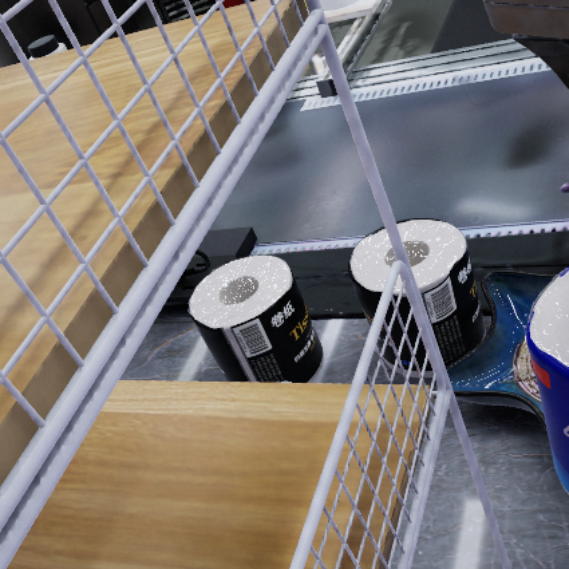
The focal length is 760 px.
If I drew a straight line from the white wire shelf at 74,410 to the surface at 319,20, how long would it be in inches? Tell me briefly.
Approximately 5.9in.

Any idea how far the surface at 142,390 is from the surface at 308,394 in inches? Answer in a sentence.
They're about 3.6in apart.

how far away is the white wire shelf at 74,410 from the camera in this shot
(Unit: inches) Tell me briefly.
Looks like 5.1in.

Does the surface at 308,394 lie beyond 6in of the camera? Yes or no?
yes

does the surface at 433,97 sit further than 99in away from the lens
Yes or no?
no

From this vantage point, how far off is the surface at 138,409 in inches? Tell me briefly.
Around 14.7in.

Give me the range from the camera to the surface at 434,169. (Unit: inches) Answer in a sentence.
Its depth is about 36.9in.

